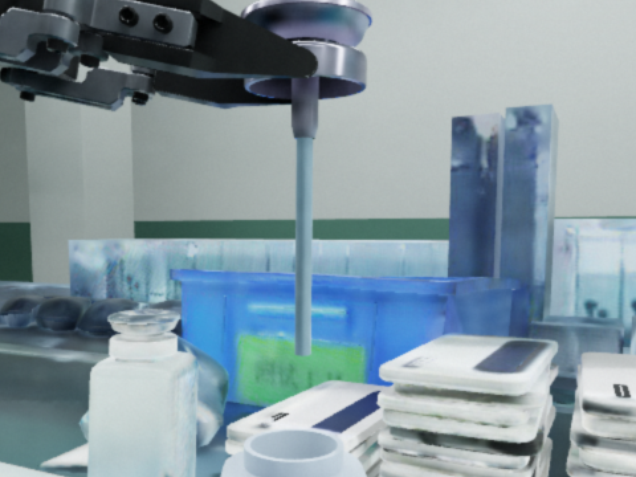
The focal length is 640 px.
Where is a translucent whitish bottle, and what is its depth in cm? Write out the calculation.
Location: (162, 475)
Endpoints: (89, 436), (195, 440)
Span in pixels = sqrt((195 - 89)**2 + (440 - 436)**2) = 106 px
Real span ~ 6.4 cm
Depth = focal length * real span / span in pixels = 640 * 6.4 / 106 = 38.6 cm
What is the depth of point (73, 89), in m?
0.239
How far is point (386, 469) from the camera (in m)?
0.348
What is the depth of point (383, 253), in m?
1.397
